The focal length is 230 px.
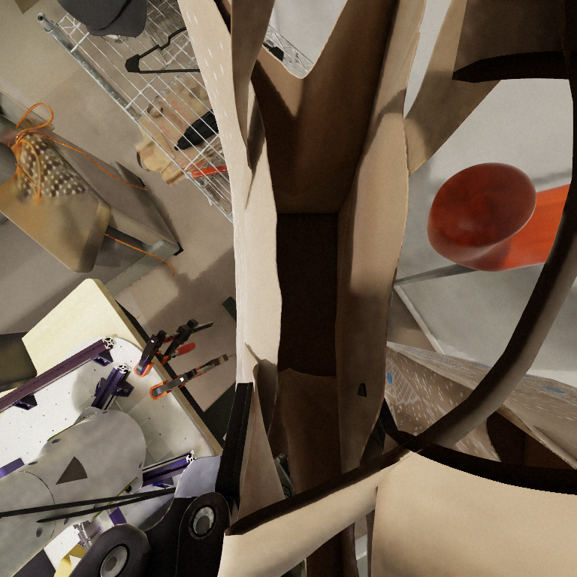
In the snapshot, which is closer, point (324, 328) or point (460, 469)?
point (460, 469)

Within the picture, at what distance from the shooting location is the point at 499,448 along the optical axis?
1.368 ft

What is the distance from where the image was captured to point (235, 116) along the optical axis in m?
0.117

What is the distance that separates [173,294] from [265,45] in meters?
1.453

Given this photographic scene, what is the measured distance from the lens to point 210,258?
1.588 meters

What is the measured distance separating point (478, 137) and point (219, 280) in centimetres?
143.3

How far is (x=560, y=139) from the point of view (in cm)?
36.4

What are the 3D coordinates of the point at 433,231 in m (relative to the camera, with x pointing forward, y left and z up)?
(0.046, -0.029, 0.011)

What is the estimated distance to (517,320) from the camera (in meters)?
0.670

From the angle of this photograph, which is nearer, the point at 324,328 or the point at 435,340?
the point at 324,328

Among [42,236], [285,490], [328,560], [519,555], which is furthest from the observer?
[285,490]

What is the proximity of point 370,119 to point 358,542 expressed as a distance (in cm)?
206.4

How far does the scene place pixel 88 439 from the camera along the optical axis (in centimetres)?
38.2

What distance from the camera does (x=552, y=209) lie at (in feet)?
0.224

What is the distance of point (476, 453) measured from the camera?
0.177 meters

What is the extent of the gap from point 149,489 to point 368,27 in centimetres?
73.4

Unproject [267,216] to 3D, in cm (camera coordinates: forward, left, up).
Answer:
(10.0, 0.9, 3.2)
